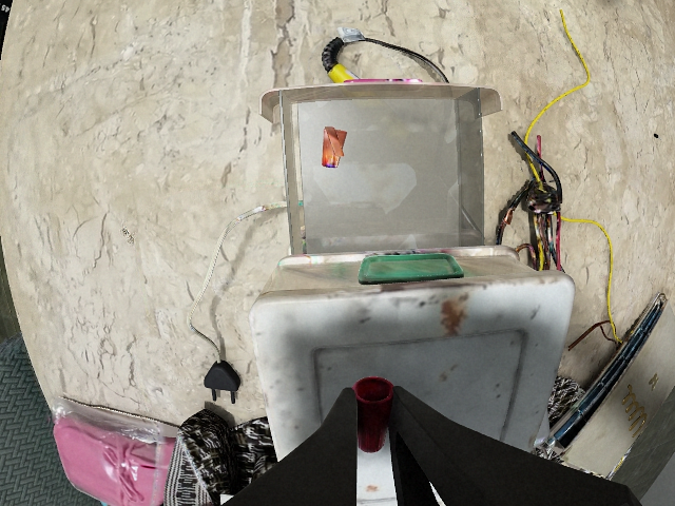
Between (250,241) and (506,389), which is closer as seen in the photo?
(506,389)

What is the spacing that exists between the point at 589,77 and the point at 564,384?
30.6 centimetres

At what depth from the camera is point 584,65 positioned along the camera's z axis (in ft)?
0.725

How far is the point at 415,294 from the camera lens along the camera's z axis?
0.113m

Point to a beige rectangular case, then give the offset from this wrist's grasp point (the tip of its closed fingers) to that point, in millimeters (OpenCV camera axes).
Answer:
(614, 422), offset (300, 144, 164)

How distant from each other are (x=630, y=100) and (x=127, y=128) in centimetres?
47.4

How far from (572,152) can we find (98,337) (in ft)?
1.622

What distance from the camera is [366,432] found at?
0.302 ft

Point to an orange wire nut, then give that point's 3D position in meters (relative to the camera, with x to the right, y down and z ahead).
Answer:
(334, 141), at (-0.001, -0.061, 0.180)

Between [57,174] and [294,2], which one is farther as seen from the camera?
[57,174]

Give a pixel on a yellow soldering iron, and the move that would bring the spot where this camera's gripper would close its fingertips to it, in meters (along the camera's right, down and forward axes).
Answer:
[338,76], offset (-0.010, -0.171, 0.123)

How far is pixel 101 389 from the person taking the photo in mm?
309

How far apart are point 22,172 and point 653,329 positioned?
707 millimetres

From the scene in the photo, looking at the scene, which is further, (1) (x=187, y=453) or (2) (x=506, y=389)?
(1) (x=187, y=453)

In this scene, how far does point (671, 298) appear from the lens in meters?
0.282

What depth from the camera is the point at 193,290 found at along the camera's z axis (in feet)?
0.909

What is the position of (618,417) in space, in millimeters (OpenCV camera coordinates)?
(317, 186, 262)

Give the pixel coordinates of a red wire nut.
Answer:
(380, 395)

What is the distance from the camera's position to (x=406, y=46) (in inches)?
8.98

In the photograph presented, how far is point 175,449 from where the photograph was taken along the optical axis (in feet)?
0.806

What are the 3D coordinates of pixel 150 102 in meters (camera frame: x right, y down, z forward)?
(-0.156, -0.125, 0.237)
